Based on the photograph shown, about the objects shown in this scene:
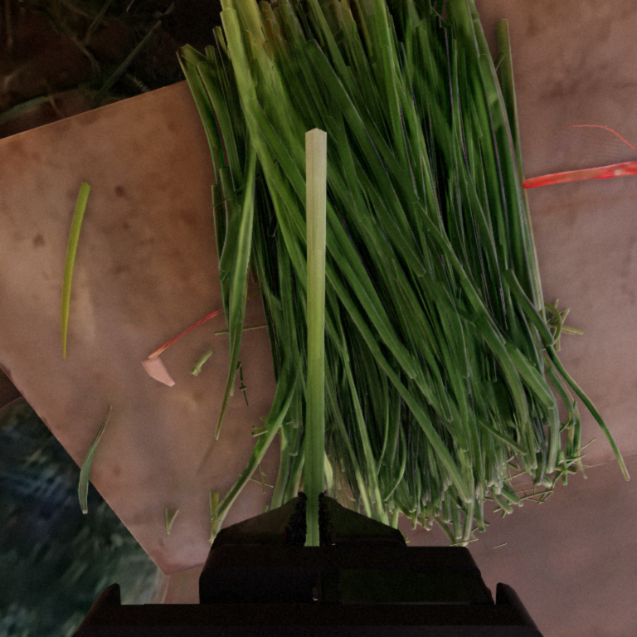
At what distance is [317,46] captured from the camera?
0.192 meters

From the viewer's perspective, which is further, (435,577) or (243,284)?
(243,284)

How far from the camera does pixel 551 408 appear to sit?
0.288 m

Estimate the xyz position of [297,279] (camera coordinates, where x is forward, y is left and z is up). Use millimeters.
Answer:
(250, 12, 22)

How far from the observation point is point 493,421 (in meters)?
0.315

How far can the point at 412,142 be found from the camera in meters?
0.216

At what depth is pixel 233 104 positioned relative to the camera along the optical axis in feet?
0.705

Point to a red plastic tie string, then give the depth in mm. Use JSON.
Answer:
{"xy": [594, 172], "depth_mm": 272}

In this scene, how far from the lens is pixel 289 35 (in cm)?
19.3

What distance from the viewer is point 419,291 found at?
255 millimetres

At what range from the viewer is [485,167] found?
0.242 metres

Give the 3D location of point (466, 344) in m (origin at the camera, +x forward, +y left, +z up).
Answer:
(0.276, -0.095, -0.017)

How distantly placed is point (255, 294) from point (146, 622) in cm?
21.6

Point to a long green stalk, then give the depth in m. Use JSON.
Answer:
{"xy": [314, 314], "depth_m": 0.137}

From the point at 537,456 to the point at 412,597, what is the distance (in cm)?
31.3

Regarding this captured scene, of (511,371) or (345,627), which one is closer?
(345,627)

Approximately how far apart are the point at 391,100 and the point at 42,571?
57.5 centimetres

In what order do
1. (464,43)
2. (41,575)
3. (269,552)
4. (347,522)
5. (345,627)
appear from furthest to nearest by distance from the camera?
(41,575)
(464,43)
(347,522)
(269,552)
(345,627)

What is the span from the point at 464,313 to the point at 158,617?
0.698ft

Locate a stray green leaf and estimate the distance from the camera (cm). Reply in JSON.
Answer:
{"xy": [65, 277], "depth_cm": 27.5}
